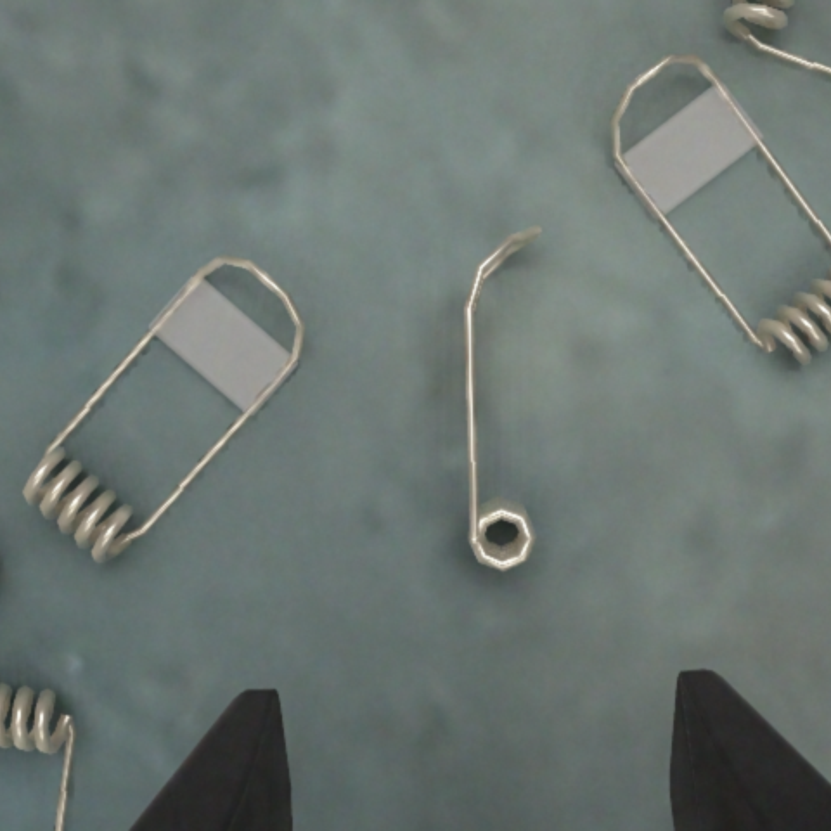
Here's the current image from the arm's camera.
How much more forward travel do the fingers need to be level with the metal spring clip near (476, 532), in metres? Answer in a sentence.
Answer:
In the gripper's forward direction, the gap from the tips to the metal spring clip near (476, 532) measures 0.039 meters.
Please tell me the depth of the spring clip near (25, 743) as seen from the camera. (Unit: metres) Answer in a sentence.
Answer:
The range from the camera to the spring clip near (25, 743) is 0.158 meters.
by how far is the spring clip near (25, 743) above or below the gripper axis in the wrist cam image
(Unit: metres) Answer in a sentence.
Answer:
The TCP, moving up or down in the tool frame to center on the spring clip near (25, 743), needs to go 0.034 meters down.
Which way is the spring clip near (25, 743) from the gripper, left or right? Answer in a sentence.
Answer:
From the hand's current position, the spring clip near (25, 743) is to the left.
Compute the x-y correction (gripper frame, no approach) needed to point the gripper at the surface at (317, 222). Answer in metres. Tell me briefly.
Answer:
Move the gripper 0.017 meters left and 0.016 meters up.
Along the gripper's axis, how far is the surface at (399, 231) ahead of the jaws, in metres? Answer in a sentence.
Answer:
Ignoring sideways offset, the surface at (399, 231) is ahead of the fingertips along the gripper's pointing direction by 0.071 meters.
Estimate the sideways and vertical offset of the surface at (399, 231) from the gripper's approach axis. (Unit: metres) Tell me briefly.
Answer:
It's 0.007 meters left and 0.015 meters up.
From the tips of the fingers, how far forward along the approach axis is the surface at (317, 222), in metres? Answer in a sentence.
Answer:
Ignoring sideways offset, the surface at (317, 222) is ahead of the fingertips along the gripper's pointing direction by 0.072 meters.
